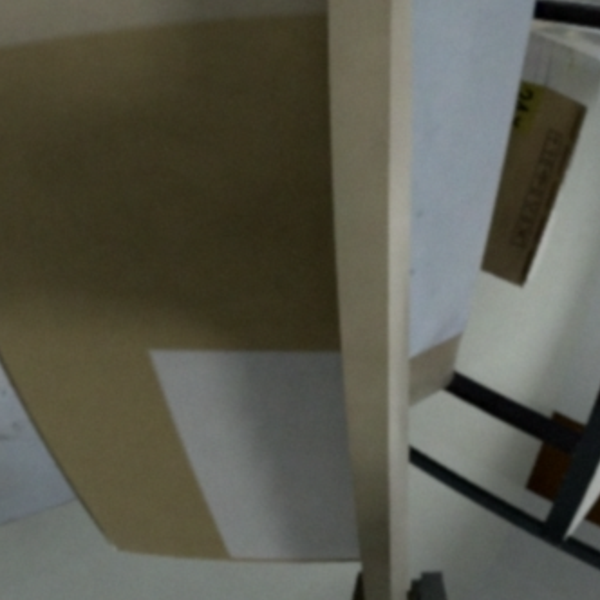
[request] How far off is pixel column 123, row 528 from whoever took this picture? (in centimetres) Digits only.
[reply] 27.3
[request] I'd like the distance from the camera to the brown cardboard box at pixel column 170, row 18. (in centimetres) Digits only.
[reply] 13.0
[request] Pick the nearer of pixel column 360, row 168 and pixel column 190, row 568.
[reply] pixel column 360, row 168
[request] Give me the depth of pixel column 252, row 427. (in centimetres) Digits only.
[reply] 21.7
